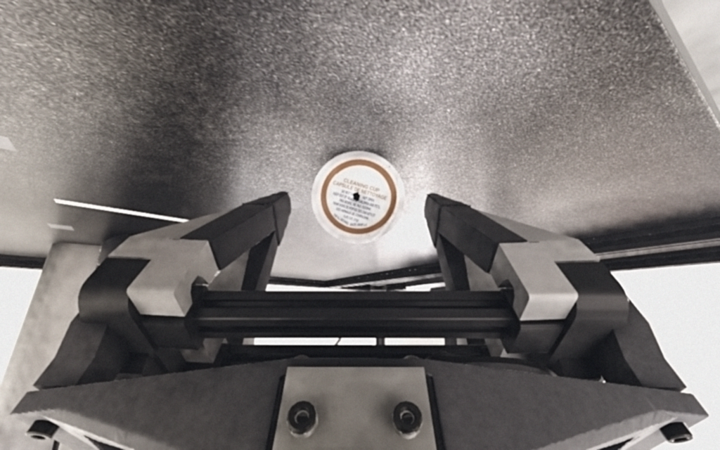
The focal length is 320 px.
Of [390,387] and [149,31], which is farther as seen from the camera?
[149,31]

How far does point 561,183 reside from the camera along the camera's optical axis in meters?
0.22

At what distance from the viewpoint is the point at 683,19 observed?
91.2 cm

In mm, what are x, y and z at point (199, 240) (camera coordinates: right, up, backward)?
(-47, -5, -93)

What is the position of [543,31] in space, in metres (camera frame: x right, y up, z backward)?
(0.059, 0.062, -0.102)

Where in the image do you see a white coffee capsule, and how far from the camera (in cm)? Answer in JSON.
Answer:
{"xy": [362, 206], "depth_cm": 17.3}

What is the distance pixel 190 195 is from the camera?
9.77 inches

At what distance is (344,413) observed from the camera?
50mm

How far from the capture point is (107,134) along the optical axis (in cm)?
16.4

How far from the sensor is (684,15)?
35.47 inches

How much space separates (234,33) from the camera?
0.10 m

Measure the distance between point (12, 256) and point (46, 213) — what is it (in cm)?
35.6

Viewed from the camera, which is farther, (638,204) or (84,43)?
(638,204)

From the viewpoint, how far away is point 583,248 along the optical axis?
0.09 m

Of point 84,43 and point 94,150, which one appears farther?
point 94,150

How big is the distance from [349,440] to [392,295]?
1.87 inches

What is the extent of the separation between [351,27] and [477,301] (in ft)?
0.30
